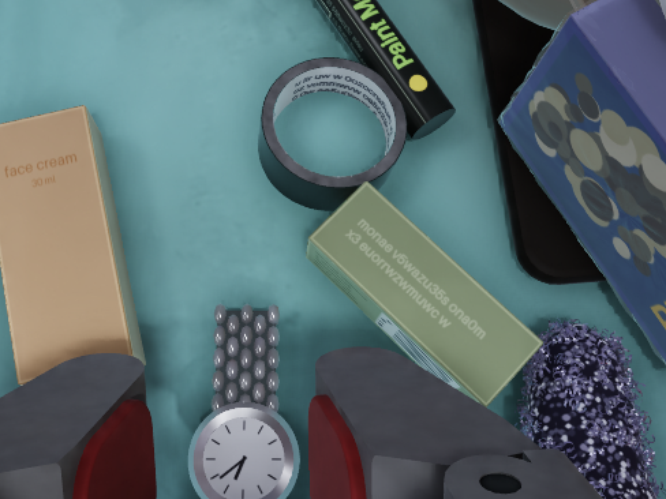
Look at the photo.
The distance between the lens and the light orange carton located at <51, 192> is 20cm.
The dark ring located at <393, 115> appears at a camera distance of 22cm.
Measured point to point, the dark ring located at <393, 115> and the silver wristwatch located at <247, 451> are 9cm apart.
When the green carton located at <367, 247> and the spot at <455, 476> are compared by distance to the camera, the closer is the spot at <455, 476>.
